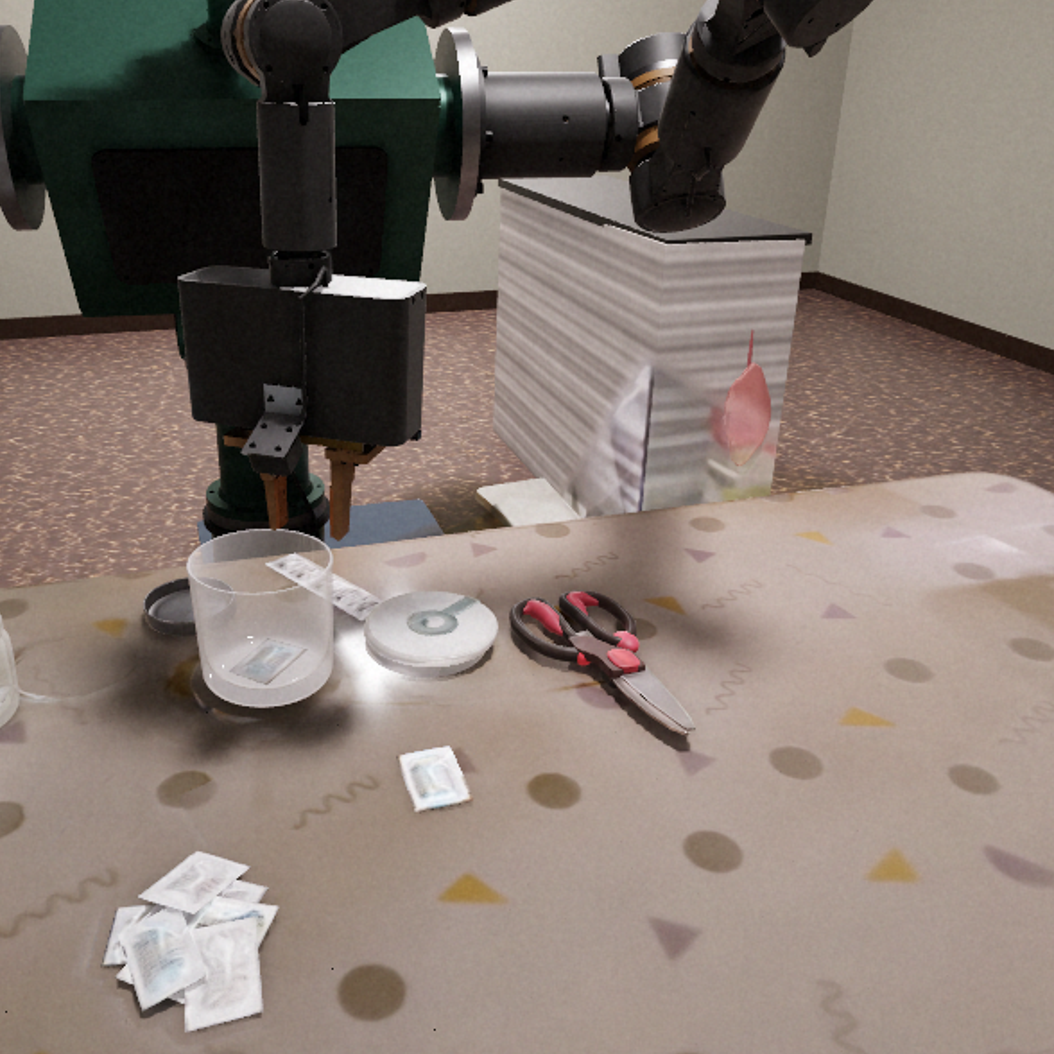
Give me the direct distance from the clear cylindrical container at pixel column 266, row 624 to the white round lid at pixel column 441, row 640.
About 5.5in.
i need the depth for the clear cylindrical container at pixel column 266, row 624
About 26.5in.
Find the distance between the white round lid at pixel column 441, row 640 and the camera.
About 29.7in.
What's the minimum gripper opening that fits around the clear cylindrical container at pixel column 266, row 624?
About 3.7in.
